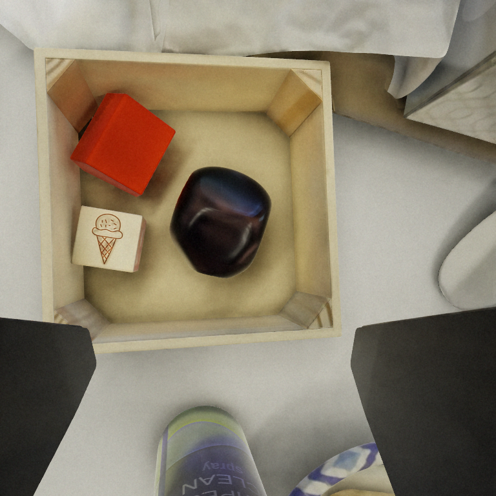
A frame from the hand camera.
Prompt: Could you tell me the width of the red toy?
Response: ~39 mm

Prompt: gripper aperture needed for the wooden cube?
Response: ~34 mm

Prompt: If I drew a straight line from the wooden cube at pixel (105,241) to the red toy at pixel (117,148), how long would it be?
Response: ~46 mm

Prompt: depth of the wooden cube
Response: ~202 mm

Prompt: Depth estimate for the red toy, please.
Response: ~200 mm

